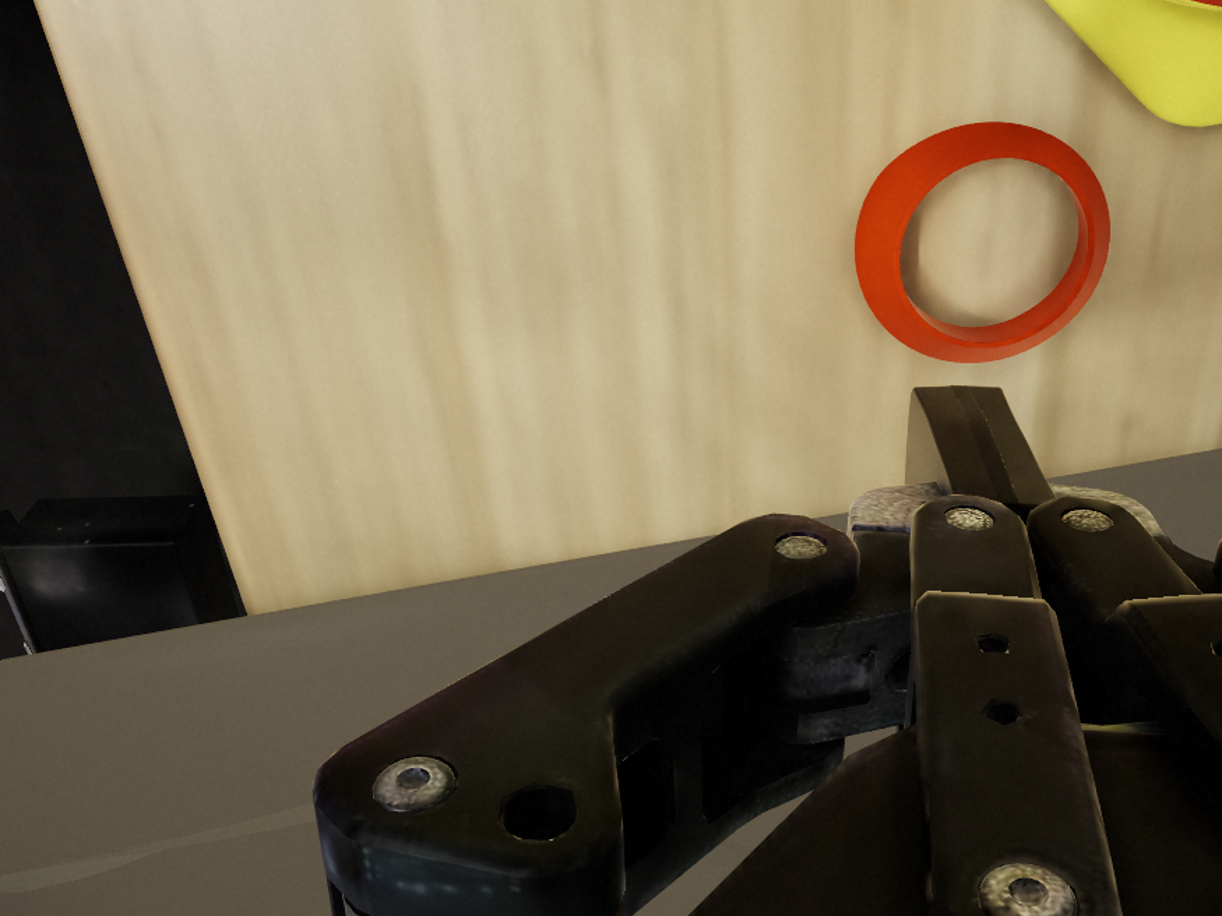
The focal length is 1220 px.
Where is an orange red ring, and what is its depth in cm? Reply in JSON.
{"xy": [985, 342], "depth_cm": 21.3}
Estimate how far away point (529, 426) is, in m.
0.233
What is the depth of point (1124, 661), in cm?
10.5
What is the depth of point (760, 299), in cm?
21.8
